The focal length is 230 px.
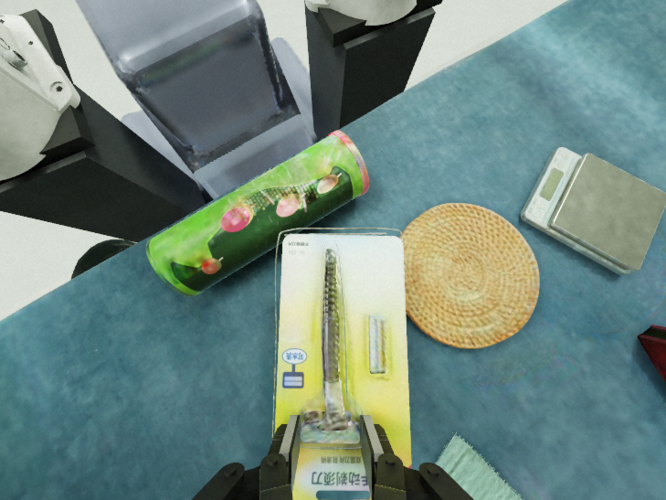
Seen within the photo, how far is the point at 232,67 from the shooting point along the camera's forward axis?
0.318 m

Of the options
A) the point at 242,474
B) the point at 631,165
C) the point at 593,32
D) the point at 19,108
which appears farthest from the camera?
the point at 593,32

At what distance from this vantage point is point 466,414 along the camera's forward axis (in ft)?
0.784

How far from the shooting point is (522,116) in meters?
0.296

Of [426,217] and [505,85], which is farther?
[505,85]

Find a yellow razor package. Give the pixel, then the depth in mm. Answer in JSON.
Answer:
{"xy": [364, 364], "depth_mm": 164}

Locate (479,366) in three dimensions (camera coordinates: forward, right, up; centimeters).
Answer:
(24.7, 15.4, -12.2)

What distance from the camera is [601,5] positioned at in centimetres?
32.8

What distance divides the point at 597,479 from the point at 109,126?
75.1cm

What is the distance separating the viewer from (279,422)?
0.156 metres

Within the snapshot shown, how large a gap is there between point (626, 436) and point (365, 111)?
0.560 meters

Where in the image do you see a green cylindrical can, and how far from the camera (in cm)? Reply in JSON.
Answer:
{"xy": [229, 228], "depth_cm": 19.3}

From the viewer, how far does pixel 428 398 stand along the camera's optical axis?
0.787 ft

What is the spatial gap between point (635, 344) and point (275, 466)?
384 millimetres

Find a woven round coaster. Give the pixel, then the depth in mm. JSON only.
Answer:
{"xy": [471, 277], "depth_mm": 255}

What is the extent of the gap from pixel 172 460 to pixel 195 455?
2.3cm

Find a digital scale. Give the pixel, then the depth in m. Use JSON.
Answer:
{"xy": [573, 193], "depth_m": 0.261}

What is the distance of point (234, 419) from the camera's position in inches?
9.06

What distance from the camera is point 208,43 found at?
0.924ft

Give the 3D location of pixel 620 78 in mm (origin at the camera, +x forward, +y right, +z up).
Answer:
(310, 378, 227)

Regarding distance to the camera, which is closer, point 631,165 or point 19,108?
point 19,108
